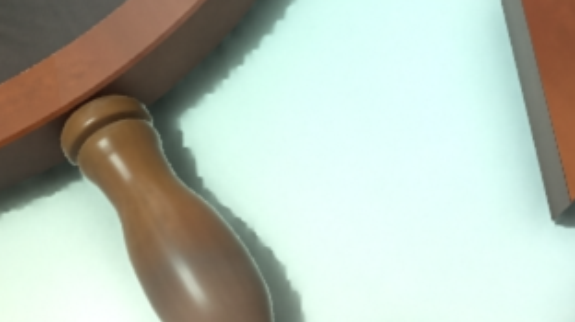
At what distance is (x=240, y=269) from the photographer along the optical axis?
16.5 cm

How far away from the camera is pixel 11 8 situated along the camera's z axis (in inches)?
7.96

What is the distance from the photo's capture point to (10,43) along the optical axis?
0.649 feet

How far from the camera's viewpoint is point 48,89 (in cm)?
18.9

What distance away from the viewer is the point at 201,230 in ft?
0.551

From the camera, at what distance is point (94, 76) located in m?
0.188

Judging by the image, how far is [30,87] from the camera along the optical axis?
0.190 meters
